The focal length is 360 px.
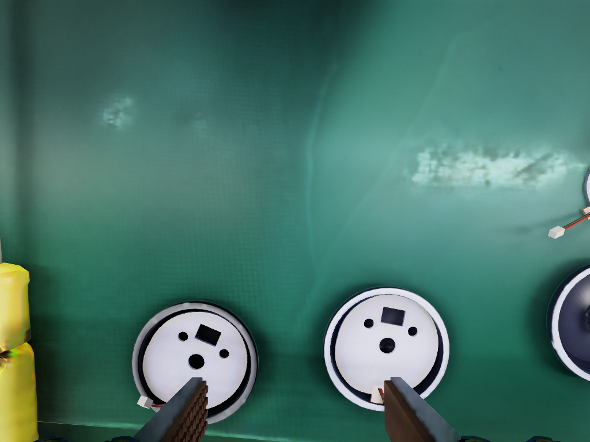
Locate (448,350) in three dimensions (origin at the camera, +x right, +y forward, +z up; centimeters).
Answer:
(8.1, 19.1, -6.8)

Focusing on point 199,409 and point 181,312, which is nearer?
point 199,409

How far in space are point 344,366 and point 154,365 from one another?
101 millimetres

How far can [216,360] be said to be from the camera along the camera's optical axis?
0.640 feet

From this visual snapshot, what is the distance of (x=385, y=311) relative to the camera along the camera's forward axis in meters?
0.201

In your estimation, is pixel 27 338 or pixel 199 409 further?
pixel 27 338

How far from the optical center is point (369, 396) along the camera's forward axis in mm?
198

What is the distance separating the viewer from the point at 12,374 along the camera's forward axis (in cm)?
18.3

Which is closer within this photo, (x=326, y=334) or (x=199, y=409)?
(x=199, y=409)

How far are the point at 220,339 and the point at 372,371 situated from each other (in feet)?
0.271

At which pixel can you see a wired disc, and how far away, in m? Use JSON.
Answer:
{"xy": [557, 232], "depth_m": 0.182}

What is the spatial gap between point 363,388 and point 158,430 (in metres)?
0.117

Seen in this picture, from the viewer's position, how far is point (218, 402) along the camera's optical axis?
0.196m

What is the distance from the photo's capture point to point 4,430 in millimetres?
182

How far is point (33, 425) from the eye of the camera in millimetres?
194

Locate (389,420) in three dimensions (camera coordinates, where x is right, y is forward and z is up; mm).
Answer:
(37, 144, -79)

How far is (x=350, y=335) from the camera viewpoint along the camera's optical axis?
0.636ft

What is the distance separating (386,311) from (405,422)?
8.2 centimetres
